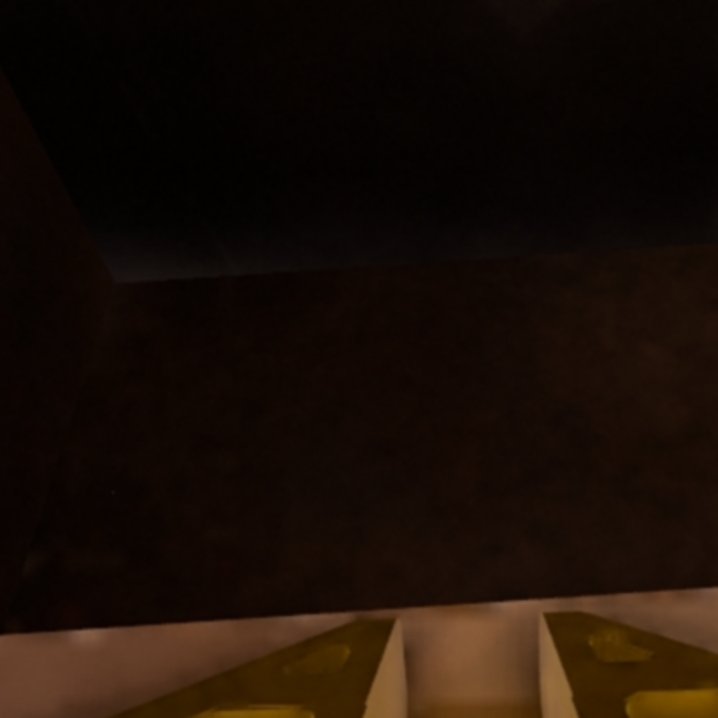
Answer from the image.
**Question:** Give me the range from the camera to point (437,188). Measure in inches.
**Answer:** approximately 34.1 inches

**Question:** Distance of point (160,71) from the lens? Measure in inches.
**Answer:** approximately 30.5 inches

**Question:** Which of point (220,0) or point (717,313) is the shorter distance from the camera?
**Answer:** point (220,0)

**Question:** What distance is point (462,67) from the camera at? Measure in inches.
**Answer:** approximately 29.5 inches

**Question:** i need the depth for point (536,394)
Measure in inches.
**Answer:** approximately 32.1 inches

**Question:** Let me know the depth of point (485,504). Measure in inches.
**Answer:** approximately 29.5 inches

